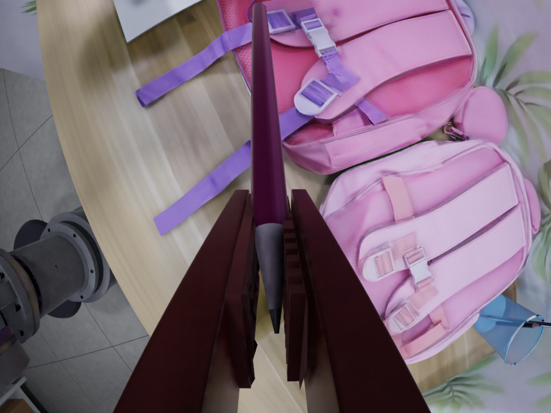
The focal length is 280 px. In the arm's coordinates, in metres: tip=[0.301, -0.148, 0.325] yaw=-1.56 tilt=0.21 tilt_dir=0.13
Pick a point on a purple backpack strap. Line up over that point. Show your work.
Purple backpack strap: pixel (238, 167)
Where the gripper would land: (276, 178)
Gap right in the image ~ -0.043 m
Gap up in the image ~ 0.014 m
Image right, in the arm's axes = (cos(yaw), sin(yaw)) = (cos(-1.56), sin(-1.56)) = (0.011, -1.000)
Image up, in the arm's axes = (-sin(yaw), cos(yaw)) = (1.000, 0.011)
Move = gap right * image right + gap up * image up = -0.043 * (0.011, -1.000) + 0.014 * (1.000, 0.011) = (0.014, 0.043) m
New position = tip + move = (0.301, -0.148) + (0.014, 0.043) = (0.315, -0.105) m
Distance to move = sqrt(0.014**2 + 0.043**2) = 0.045 m
Lined up already (within 0.02 m)? 0.045 >= 0.02, so no
